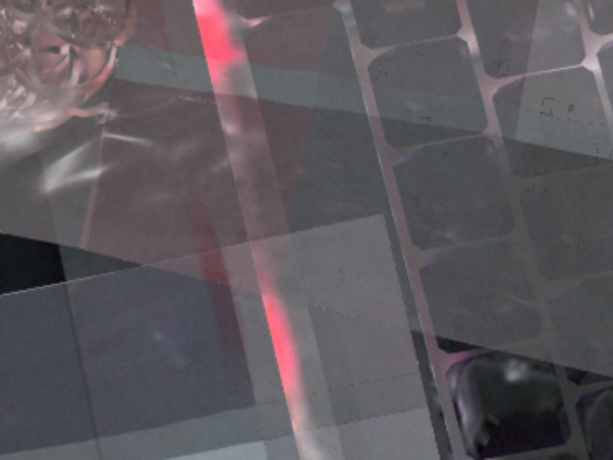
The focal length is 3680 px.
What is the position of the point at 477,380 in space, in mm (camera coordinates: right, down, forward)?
(28, 24, 598)

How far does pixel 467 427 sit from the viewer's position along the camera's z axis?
1.970ft

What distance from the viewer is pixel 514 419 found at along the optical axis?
595mm

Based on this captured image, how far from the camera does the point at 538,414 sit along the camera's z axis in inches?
23.44

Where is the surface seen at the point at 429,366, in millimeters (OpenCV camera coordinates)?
(20, 22, 598)

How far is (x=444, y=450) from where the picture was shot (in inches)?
23.29

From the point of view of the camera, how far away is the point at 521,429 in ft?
1.959

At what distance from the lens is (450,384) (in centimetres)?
60.5

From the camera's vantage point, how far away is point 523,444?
1.969 ft

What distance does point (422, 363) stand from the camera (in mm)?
598

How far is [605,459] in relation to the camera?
1.960 ft
